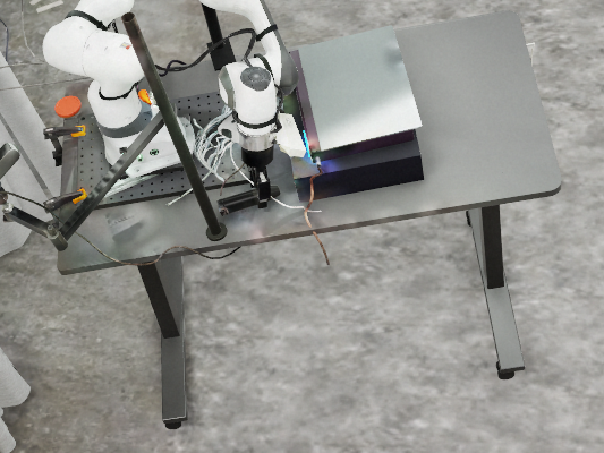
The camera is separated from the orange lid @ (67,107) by 11 feet.
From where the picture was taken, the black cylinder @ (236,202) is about 10 feet away.
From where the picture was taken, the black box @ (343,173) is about 10 feet away.
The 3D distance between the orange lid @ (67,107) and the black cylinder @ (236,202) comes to 2 feet.
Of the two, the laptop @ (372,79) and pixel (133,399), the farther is pixel (133,399).
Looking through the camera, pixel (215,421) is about 12 feet away.
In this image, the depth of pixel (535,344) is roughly 12 feet.
